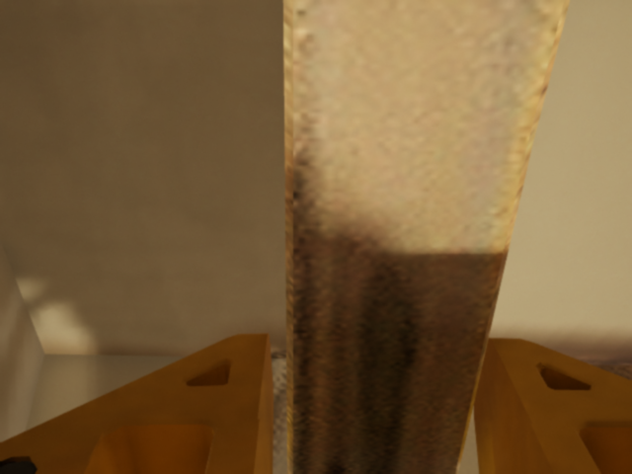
From where the picture was taken, the spot at pixel (x=152, y=415) is about 74 mm away.
A straight line from the spot at pixel (x=629, y=431) to the spot at pixel (x=152, y=415) would be 47 mm long.
In this image, the depth of the spot at pixel (x=194, y=417) is roughly 73 mm.
The spot at pixel (x=206, y=246) has a depth from the camera of 172 mm.
Seen from the camera, the spot at pixel (x=30, y=229) lies at a depth of 165 mm.
